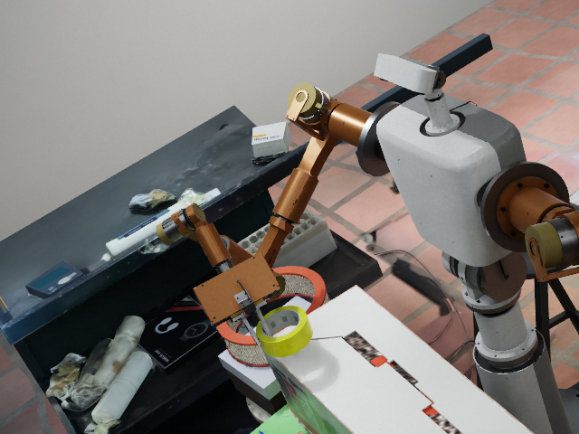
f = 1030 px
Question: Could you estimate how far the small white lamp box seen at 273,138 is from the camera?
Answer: 266 centimeters

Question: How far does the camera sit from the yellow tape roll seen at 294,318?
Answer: 211 centimeters

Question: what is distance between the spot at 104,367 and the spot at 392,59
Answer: 133 centimeters

